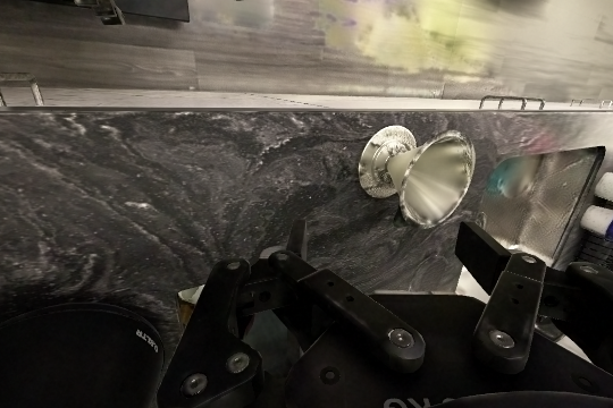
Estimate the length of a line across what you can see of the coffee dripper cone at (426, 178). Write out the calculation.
Real size ≈ 12.8 cm
Opposite edges: (358, 173), (469, 182)
Size in the image = sqrt((469 - 358)^2 + (182 - 173)^2) = 111 px
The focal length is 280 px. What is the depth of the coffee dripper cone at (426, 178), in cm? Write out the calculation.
Distance = focal length * real size / size in the image = 280 * 12.8 / 111 = 32.3 cm
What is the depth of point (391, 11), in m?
1.211
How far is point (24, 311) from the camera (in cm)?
23.0
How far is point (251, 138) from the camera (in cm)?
26.7
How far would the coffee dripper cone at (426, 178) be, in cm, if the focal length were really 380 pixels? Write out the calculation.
Distance = focal length * real size / size in the image = 380 * 12.8 / 111 = 43.8 cm
